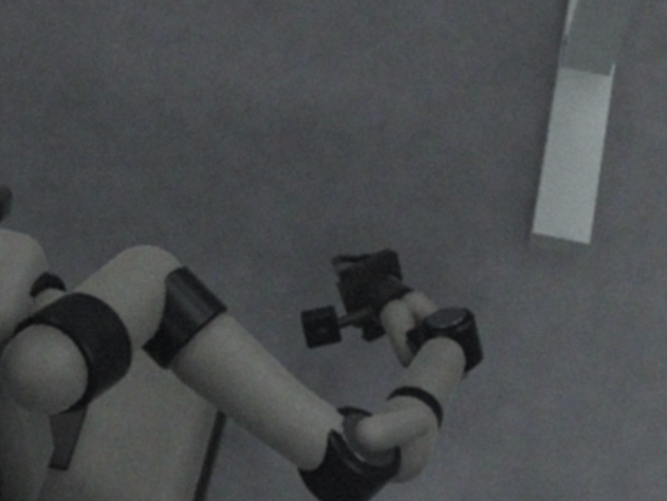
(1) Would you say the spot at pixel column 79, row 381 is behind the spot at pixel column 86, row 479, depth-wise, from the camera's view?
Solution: No.
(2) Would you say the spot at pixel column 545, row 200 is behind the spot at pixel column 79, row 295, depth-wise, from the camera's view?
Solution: Yes.
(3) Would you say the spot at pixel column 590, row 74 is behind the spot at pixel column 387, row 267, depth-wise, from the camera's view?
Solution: Yes.
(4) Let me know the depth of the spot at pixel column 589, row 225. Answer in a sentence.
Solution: That's 2.31m.
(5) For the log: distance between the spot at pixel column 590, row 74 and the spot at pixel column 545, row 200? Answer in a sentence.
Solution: They're about 0.24m apart.
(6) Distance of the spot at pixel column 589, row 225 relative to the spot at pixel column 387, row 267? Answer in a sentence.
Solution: That's roughly 0.41m.
